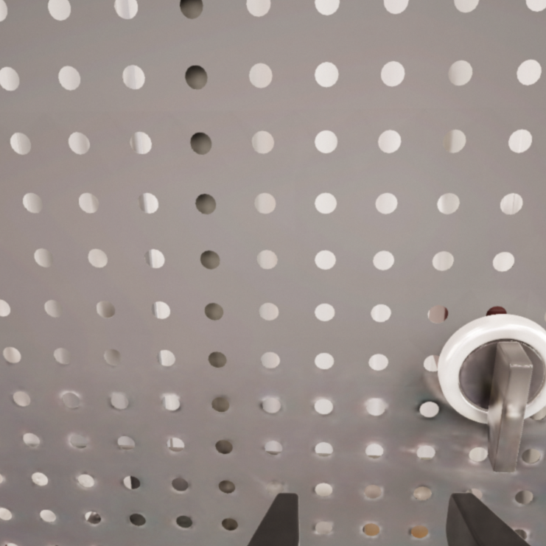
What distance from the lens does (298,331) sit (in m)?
0.169

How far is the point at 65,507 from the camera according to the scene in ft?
0.663

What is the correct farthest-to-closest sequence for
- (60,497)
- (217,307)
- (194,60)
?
(60,497) → (217,307) → (194,60)

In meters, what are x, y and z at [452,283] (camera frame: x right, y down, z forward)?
(0.049, 0.003, 0.159)

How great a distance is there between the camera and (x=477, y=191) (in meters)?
0.149

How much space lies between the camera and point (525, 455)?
660 millimetres

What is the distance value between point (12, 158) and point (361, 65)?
9.4 centimetres

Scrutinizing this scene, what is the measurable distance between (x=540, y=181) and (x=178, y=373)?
0.377 feet

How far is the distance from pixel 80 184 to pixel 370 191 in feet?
0.253

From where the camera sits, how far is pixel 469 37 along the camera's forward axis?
13.6 cm

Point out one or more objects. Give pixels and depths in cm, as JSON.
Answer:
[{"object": "rotary switch", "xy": [519, 376], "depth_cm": 14.6}]

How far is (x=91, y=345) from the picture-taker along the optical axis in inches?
6.99

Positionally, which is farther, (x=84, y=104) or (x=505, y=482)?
(x=505, y=482)

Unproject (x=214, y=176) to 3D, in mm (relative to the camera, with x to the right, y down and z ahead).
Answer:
(-15, -25, 154)

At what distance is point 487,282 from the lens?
0.158 meters

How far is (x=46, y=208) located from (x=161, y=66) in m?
0.051

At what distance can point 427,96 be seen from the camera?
0.465ft

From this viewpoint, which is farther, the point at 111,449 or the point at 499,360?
the point at 111,449
